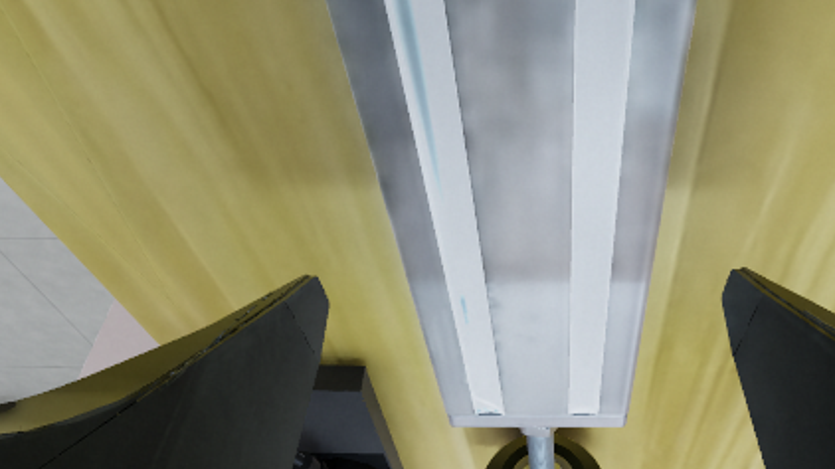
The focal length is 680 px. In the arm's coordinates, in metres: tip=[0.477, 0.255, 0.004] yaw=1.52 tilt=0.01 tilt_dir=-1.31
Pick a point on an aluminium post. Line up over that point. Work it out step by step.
Aluminium post: at (547, 64)
Where the gripper would land: (520, 227)
Error right in the picture ≈ 0.006 m
Error up in the picture ≈ 0.043 m
Picture right, in the arm's axes = (cos(yaw), sin(yaw)) = (cos(1.52), sin(1.52)) = (0.051, 0.999)
Picture up, in the arm's axes = (-sin(yaw), cos(yaw)) = (-0.999, 0.051)
Move = error right × picture right + error up × picture up = 0.006 × (0.051, 0.999) + 0.043 × (-0.999, 0.051) = (-0.043, 0.008) m
New position = tip + move = (0.477, 0.255) + (-0.043, 0.008) = (0.434, 0.263) m
Length of the move = √((-0.043)² + 0.008²) = 0.044 m
Lined up before moving (within 0.02 m)? 0.044 ≥ 0.02, so no
